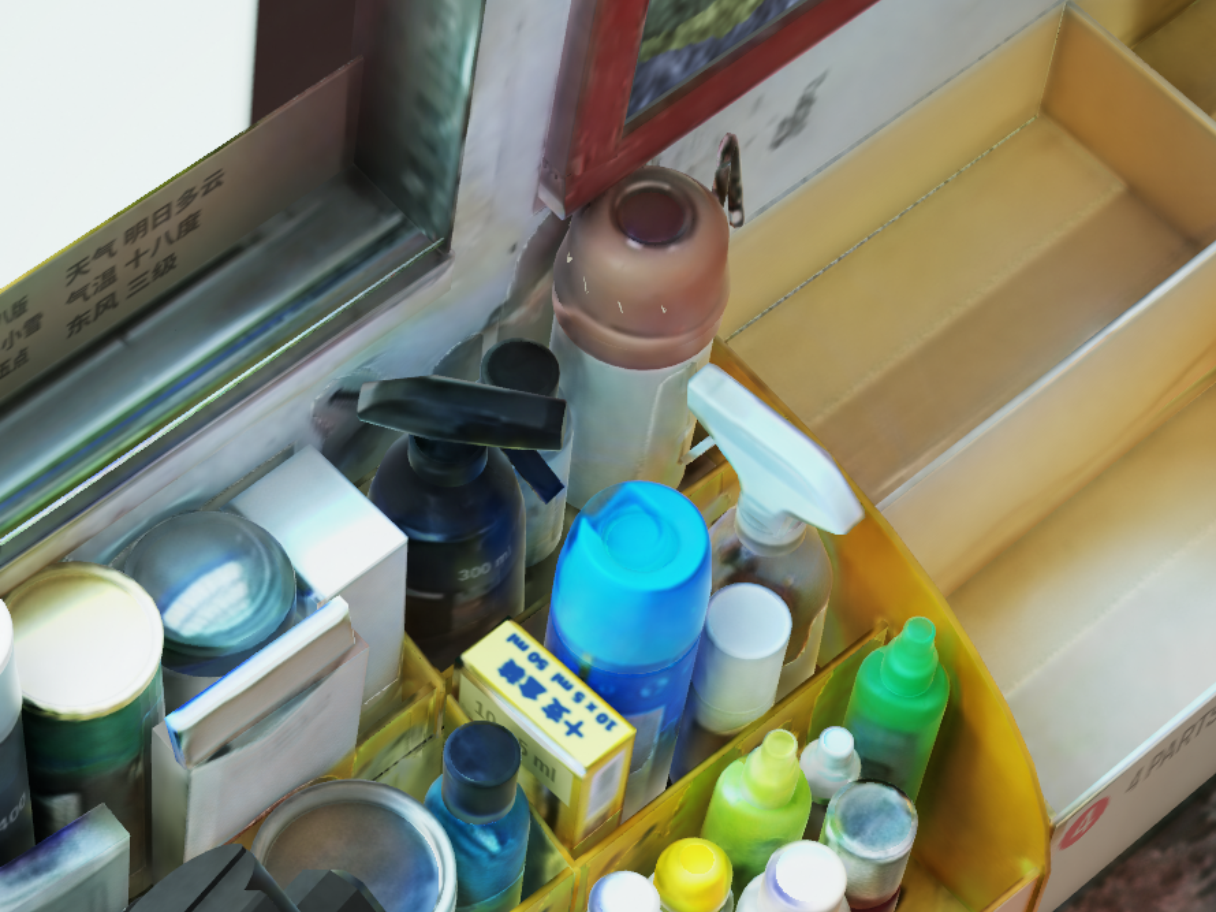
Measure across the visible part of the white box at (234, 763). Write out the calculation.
True span ≈ 10.8 cm
Opposite edges: (151, 822), (366, 671)
Span in the image = √((366 - 151)² + (822 - 671)²) = 263 px
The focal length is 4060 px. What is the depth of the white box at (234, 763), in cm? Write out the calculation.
Depth = focal length · true span / span in the image = 4060 · 10.8 / 263 = 166.7 cm
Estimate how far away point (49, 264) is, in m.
1.541
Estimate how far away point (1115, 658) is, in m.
1.967
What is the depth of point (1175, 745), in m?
1.871
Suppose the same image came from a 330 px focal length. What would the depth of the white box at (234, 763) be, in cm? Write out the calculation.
Depth = focal length · true span / span in the image = 330 · 10.8 / 263 = 13.6 cm
